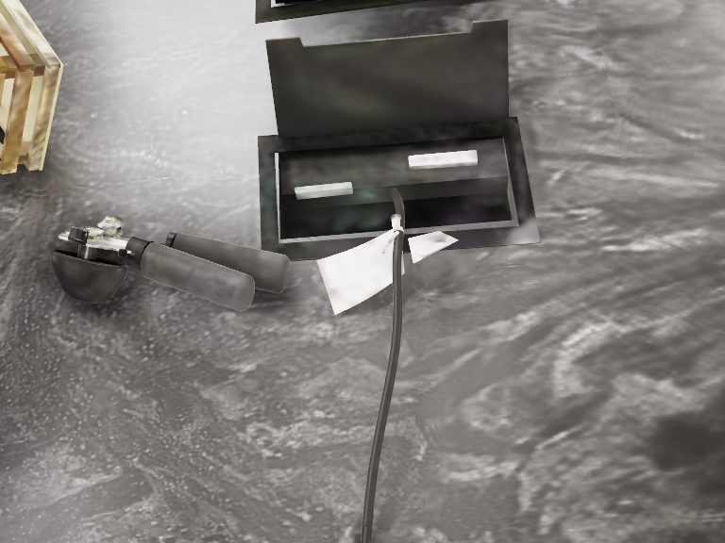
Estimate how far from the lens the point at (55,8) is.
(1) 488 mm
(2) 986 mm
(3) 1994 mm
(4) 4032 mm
2
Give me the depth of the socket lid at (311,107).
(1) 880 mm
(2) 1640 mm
1
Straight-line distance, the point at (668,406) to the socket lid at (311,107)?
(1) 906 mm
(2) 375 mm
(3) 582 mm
2
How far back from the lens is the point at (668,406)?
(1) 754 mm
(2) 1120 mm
1
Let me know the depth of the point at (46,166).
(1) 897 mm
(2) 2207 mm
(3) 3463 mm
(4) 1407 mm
1
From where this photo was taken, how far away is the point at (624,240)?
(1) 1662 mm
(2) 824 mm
2
